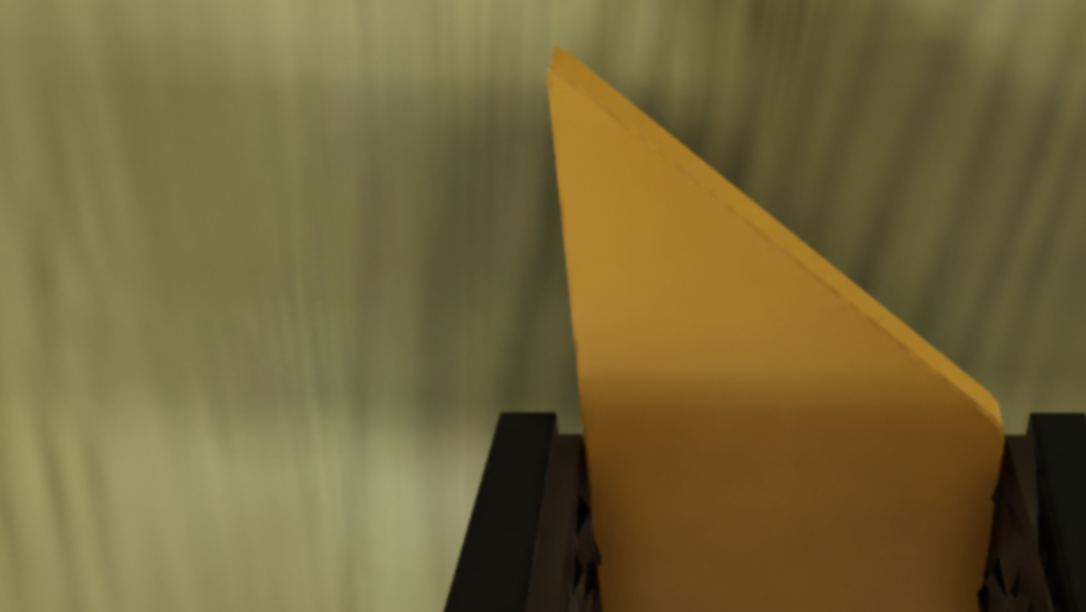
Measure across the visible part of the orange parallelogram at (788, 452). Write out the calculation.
Real size ≈ 3.0 cm
Opposite edges: (587, 473), (1003, 430)
Size in pixels = √((1003 - 587)² + (473 - 430)²) = 418 px
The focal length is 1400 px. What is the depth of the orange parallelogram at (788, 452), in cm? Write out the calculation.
Depth = focal length × real size / size in pixels = 1400 × 3.0 / 418 = 10.0 cm
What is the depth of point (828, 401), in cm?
9.6
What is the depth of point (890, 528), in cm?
10.4
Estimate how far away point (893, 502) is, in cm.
10.2
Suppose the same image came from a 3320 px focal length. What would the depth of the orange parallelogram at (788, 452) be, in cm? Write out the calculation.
Depth = focal length × real size / size in pixels = 3320 × 3.0 / 418 = 23.8 cm
